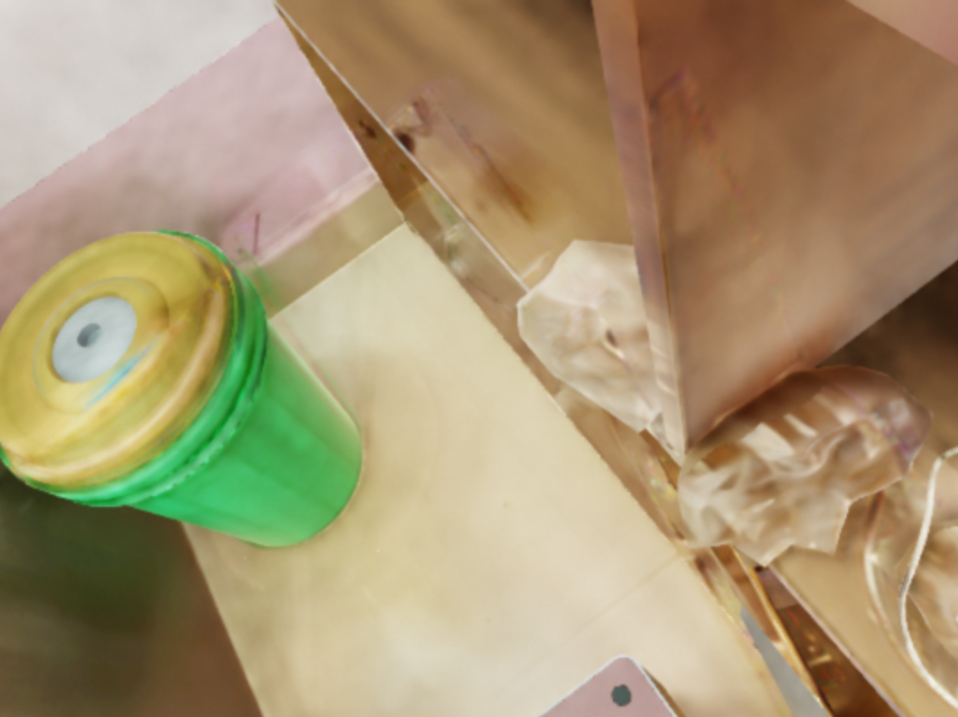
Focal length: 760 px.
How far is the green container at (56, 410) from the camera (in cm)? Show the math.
Real size ≈ 24.5 cm
Edges: (8, 458), (213, 252)
Size in the image = √((213 − 8)² + (458 − 252)²) = 291 px
Depth = focal length × real size ÷ size in the image = 760 × 24.5 ÷ 291 = 64.0 cm
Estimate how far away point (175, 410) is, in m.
0.630
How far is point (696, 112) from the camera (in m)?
0.204
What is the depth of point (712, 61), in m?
0.192
